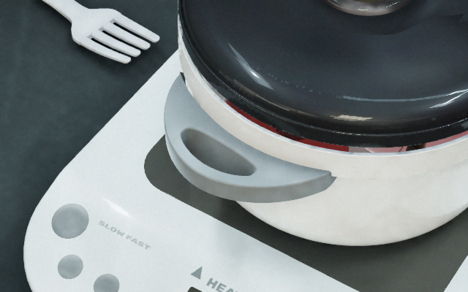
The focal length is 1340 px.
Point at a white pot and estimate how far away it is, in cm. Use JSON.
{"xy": [384, 187], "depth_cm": 40.3}
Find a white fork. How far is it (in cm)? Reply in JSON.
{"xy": [78, 17], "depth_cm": 55.4}
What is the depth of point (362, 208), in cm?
41.1
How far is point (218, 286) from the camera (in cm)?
43.2
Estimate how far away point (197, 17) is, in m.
0.41
